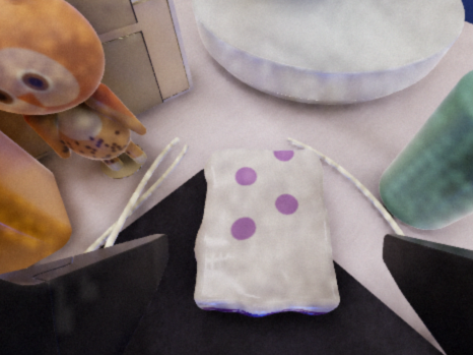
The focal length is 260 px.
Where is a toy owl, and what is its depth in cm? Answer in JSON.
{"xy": [2, 51], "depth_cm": 7.8}
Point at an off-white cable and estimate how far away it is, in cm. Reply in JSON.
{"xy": [128, 208], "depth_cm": 13.0}
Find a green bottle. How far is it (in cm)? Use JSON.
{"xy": [446, 171], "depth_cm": 10.0}
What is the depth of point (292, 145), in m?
0.17
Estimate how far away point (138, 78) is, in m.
0.16
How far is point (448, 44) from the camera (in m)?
0.17
